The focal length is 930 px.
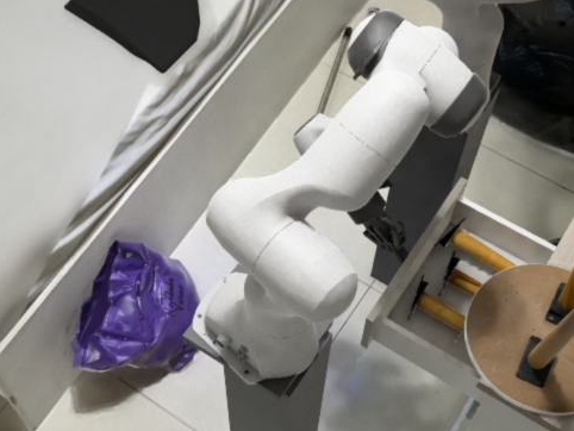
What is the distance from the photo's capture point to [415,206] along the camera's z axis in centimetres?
218.2

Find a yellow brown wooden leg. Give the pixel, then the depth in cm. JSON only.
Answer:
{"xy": [540, 363], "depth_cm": 155.0}

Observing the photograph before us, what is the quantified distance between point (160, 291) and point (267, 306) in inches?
39.72

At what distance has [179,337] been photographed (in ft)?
7.67

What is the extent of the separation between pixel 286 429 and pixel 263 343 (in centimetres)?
30.5

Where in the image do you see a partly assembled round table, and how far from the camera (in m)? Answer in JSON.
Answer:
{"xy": [573, 378], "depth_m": 1.594}

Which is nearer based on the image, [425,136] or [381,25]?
[381,25]

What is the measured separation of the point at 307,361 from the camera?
5.198 ft

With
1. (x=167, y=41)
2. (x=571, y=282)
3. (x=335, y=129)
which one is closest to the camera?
(x=335, y=129)

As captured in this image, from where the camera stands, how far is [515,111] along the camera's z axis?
274.1 cm

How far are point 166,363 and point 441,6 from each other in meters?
1.21

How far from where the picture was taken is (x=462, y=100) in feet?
4.32

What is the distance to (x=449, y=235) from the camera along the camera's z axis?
6.127 feet

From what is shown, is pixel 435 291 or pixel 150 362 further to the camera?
pixel 150 362

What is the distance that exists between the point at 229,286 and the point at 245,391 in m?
0.23

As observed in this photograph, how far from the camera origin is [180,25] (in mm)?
2249

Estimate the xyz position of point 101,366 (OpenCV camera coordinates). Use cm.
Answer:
(-44.0, 35.8, 220.1)

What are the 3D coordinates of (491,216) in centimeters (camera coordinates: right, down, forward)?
(40.7, 0.1, 186.1)

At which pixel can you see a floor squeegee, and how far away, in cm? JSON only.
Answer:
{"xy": [349, 31], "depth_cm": 300.5}

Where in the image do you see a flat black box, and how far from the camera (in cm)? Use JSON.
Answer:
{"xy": [167, 20], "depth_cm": 224.7}

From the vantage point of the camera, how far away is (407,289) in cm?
187.0

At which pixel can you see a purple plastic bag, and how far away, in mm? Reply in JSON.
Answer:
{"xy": [148, 293], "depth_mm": 2306}
